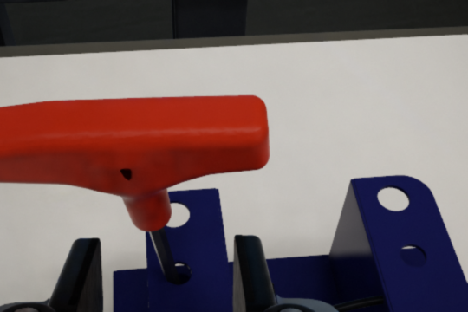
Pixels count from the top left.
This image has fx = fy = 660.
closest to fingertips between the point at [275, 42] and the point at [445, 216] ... the point at [445, 216]
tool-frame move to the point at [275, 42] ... right by 2.2 in, then up by 1.1 in, then forward by 9.4 in
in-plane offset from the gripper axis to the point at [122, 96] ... left by 1.2 in, then up by 0.1 in
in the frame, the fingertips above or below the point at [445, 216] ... below
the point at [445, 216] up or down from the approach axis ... down
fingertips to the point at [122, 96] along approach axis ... 7.8 in
